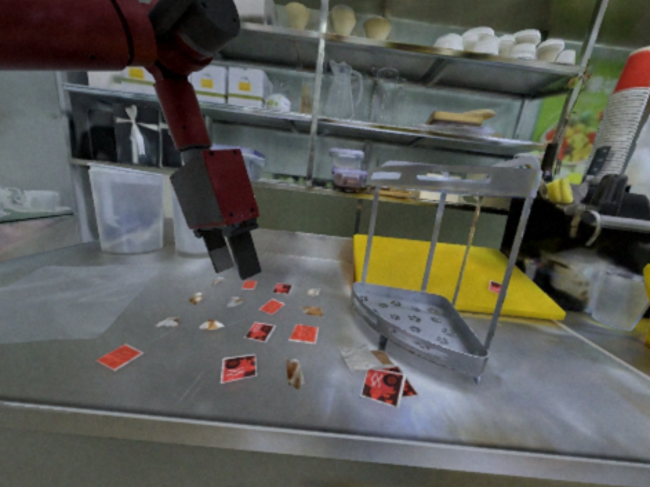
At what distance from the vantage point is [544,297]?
0.646 m

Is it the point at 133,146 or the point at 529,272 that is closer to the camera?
the point at 529,272

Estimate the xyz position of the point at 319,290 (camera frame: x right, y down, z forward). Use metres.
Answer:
(-0.013, 0.135, 0.655)

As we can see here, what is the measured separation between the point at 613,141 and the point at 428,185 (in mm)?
894

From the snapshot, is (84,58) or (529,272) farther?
(529,272)

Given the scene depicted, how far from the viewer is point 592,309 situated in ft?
2.249

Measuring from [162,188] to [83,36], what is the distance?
2.451 feet

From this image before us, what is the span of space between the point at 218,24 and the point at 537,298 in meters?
0.910

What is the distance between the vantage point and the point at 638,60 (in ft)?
2.162

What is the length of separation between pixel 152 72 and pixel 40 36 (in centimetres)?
13.3

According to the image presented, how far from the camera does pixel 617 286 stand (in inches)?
23.40

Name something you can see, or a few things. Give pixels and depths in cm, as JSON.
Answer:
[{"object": "translucent plastic container", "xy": [120, 209], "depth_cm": 73.3}, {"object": "red packet", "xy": [388, 392], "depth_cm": 33.5}]

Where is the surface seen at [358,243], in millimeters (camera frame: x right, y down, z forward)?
(127, 2, 846)

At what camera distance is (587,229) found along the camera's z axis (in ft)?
2.019

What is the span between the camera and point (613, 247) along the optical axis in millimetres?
628

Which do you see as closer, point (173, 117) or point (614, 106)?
point (173, 117)

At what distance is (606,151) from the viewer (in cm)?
66.4

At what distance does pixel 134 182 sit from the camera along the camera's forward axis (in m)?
0.731
